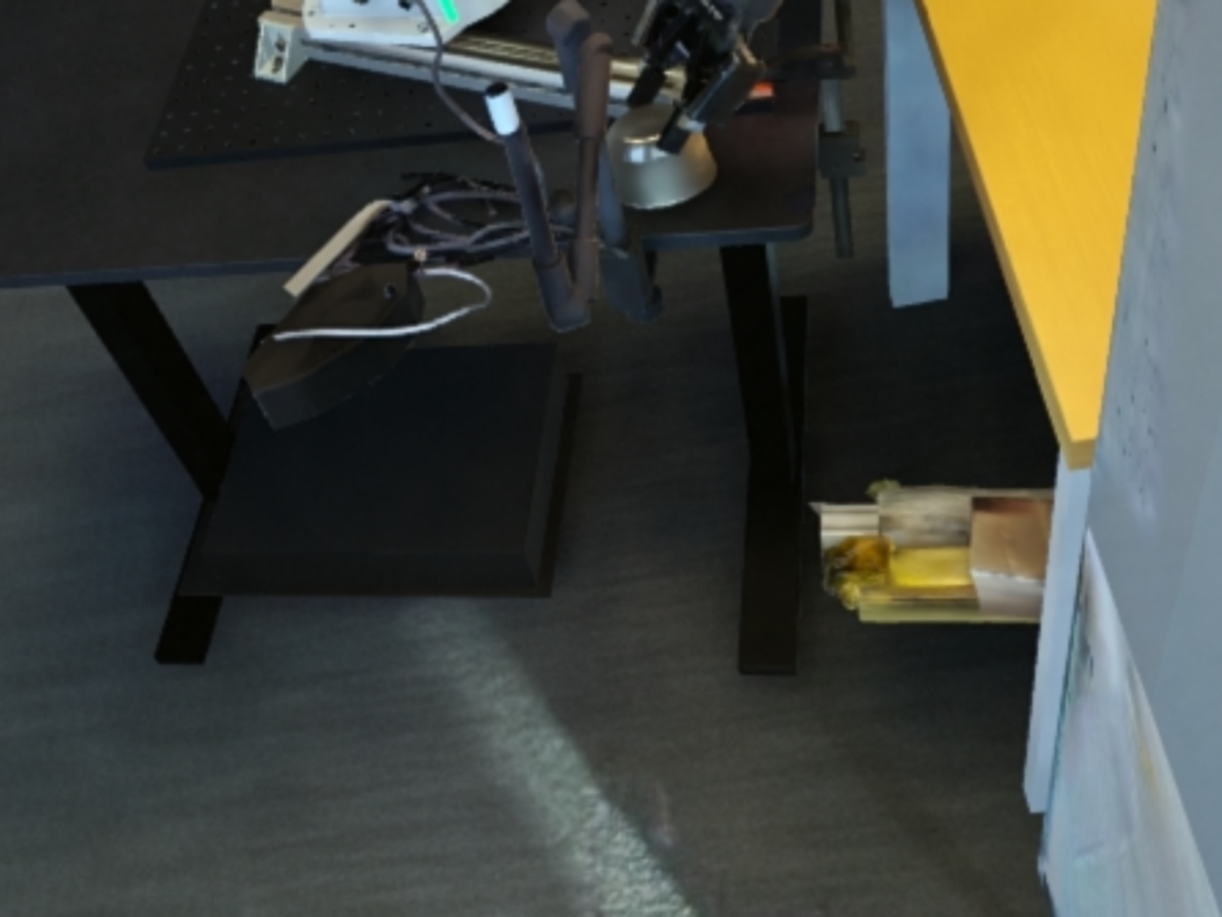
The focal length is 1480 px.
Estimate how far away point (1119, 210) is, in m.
1.18
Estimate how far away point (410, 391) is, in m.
2.08
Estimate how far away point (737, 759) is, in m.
1.78
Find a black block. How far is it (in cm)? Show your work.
Position in the image: (292, 374)
Endpoints: (253, 390), (419, 285)
Apparent size = √((419 - 253)² + (390 - 285)²) = 196 px
Actual size ≈ 17.5 cm
Depth = focal length × actual size / apparent size = 1480 × 17.5 / 196 = 132.1 cm
